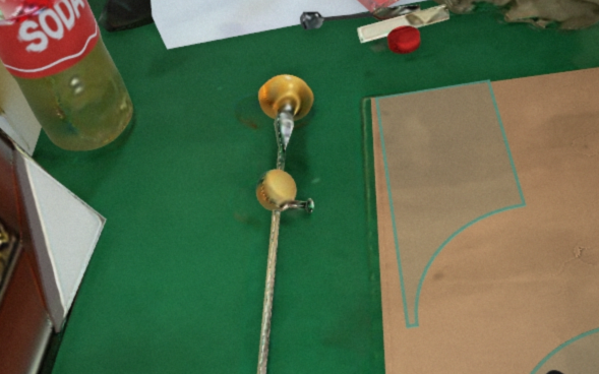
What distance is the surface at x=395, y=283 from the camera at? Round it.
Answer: 56 centimetres
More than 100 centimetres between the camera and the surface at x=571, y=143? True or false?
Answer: False
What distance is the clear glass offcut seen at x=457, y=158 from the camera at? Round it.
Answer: 62 centimetres
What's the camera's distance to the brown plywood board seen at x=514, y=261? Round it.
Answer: 55 centimetres
